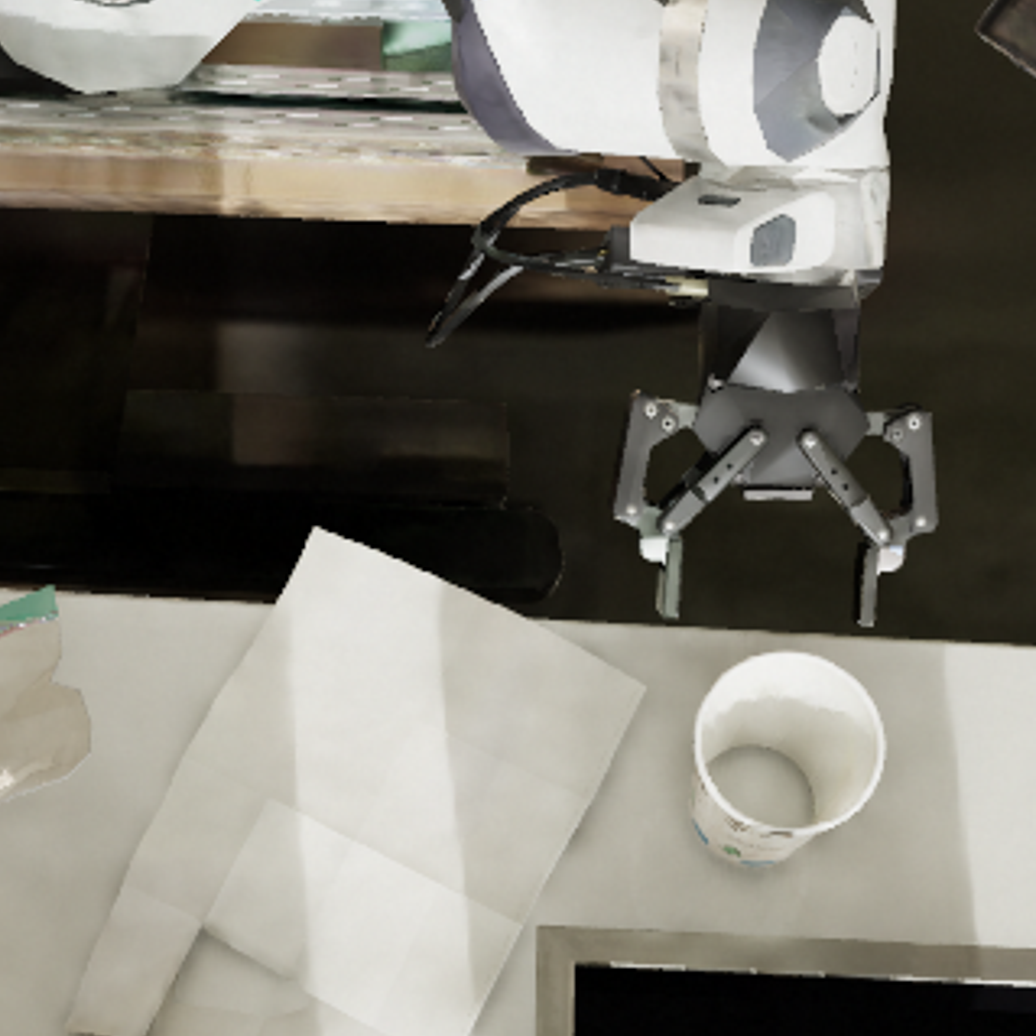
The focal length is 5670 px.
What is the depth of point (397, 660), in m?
2.714
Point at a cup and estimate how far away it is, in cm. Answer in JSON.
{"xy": [803, 742], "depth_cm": 269.1}
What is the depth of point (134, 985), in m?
2.636
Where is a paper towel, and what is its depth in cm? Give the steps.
Position in the image: (319, 839)
Edges: (179, 766), (516, 935)
Span in pixels = √((516 - 179)² + (935 - 766)²) = 377 px
True span ≈ 17.8 cm
Depth = focal length · true span / span in pixels = 5670 · 17.8 / 377 = 267.7 cm
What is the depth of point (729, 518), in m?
3.690
